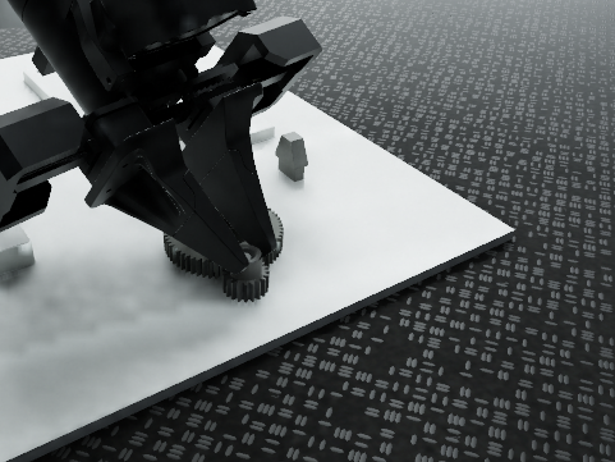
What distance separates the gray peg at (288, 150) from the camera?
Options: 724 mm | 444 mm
444 mm

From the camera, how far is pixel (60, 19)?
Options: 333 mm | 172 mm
333 mm

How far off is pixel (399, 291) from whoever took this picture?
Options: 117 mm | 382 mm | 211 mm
382 mm

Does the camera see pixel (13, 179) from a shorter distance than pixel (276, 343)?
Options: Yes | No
Yes

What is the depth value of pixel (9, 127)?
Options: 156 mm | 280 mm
280 mm

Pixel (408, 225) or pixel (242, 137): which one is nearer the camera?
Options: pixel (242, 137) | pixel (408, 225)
pixel (242, 137)

